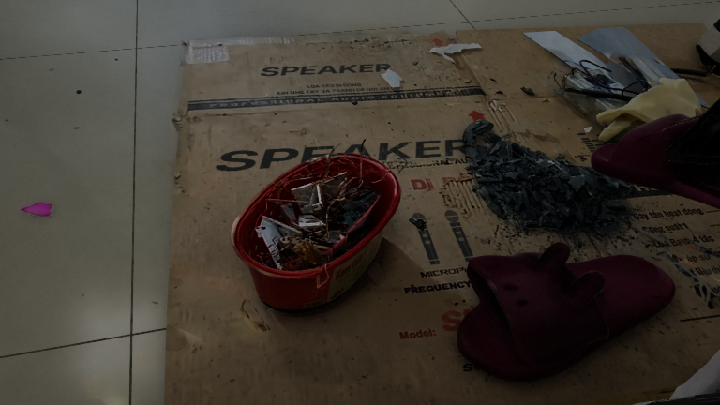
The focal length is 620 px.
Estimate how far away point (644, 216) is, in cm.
76.6
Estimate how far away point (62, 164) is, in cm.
80.6
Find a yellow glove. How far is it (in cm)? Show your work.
Pixel: (673, 94)
Opposite edges: (597, 119), (694, 92)
Apparent size = sqrt((694 - 597)^2 + (119 - 92)^2) = 101 px
True size: about 13.7 cm
Depth = focal length * true size / apparent size = 620 * 13.7 / 101 = 84.1 cm
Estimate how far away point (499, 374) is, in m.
0.58
